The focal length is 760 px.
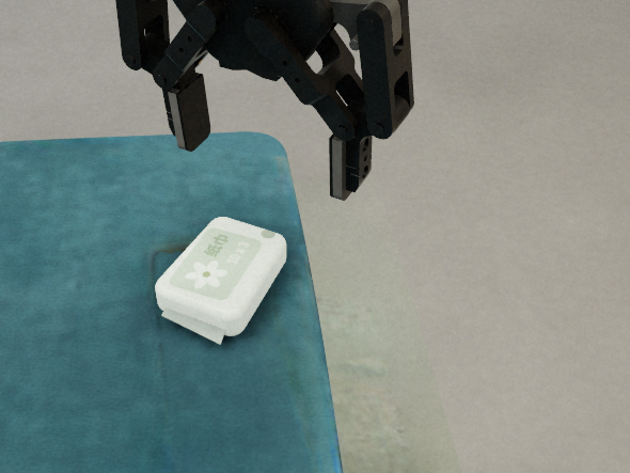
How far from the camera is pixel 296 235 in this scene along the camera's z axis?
505mm

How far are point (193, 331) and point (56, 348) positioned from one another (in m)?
0.079

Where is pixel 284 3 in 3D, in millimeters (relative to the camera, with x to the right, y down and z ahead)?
(-13, -97, 314)

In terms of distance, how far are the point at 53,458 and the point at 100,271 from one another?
0.437 feet

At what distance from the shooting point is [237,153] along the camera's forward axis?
1.881ft

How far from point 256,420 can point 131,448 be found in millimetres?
65

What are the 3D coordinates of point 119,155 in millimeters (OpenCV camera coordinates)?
(-147, -61, 568)

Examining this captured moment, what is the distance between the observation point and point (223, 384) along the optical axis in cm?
41.3

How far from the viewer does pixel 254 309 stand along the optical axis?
445 millimetres

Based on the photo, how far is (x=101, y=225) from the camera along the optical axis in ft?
1.667

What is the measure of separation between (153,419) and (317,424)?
8.6cm

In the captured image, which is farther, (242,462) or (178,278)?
(178,278)

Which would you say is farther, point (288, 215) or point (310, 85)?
point (288, 215)

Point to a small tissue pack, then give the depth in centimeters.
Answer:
(230, 256), 45.7 centimeters

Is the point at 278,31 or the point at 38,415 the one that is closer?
the point at 278,31

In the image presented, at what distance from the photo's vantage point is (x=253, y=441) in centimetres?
38.7

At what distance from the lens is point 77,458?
1.237 ft

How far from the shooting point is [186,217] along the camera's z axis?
517 mm
